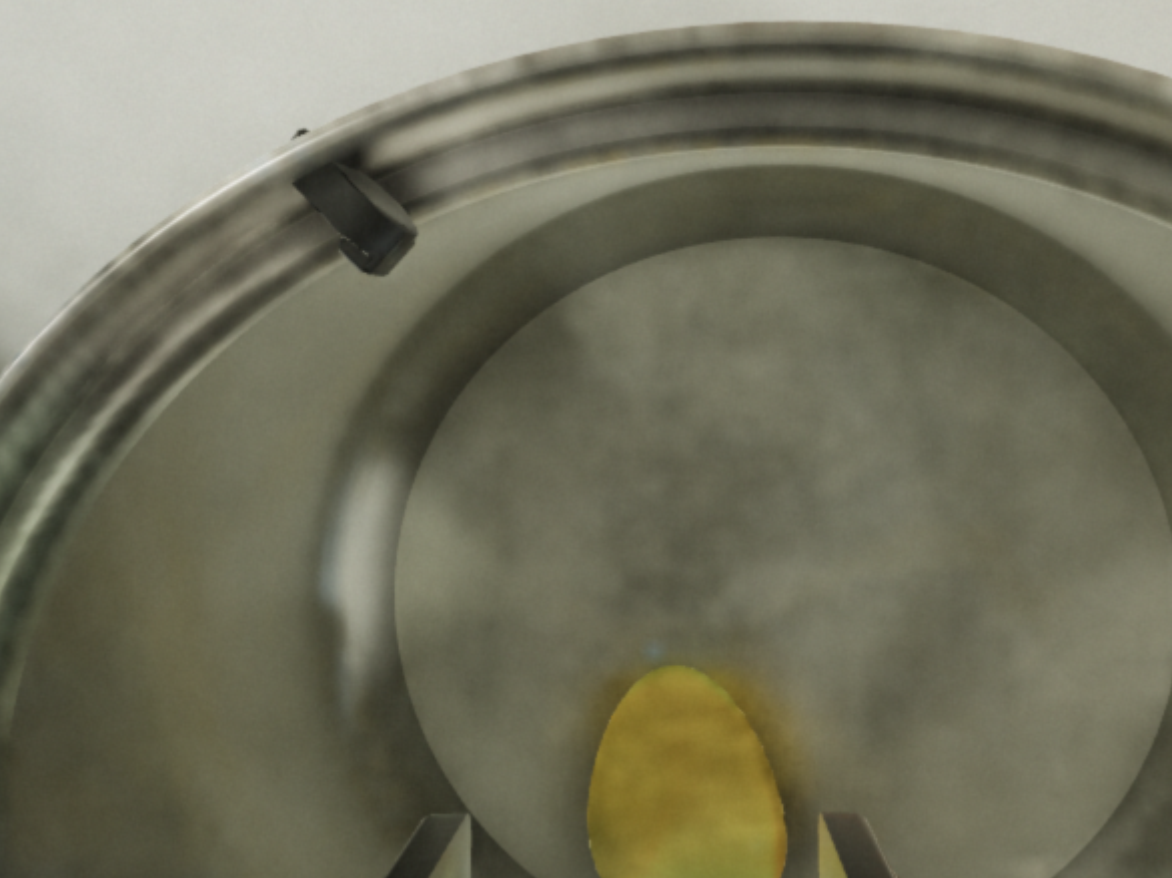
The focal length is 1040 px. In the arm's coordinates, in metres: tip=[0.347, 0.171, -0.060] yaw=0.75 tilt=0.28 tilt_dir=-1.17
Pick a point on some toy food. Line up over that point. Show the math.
Toy food: pixel (662, 786)
Where the gripper would land: (658, 805)
Offset right in the picture: about 0.001 m
Offset up in the picture: about 0.004 m
Picture right, in the arm's axes = (cos(yaw), sin(yaw)) = (cos(0.75), sin(0.75)) = (0.732, 0.682)
Picture up, in the arm's axes = (-sin(yaw), cos(yaw)) = (-0.682, 0.732)
Move = offset right * picture right + offset up * picture up = 0.001 * (0.732, 0.682) + 0.004 * (-0.682, 0.732) = (-0.002, 0.004) m
Goal = tip + move = (0.347, 0.171) + (-0.002, 0.004) = (0.345, 0.175) m
Distance to move = sqrt((-0.002)^2 + 0.004^2) = 0.004 m
Lined up before moving (within 0.02 m)? 0.004 < 0.02, so yes
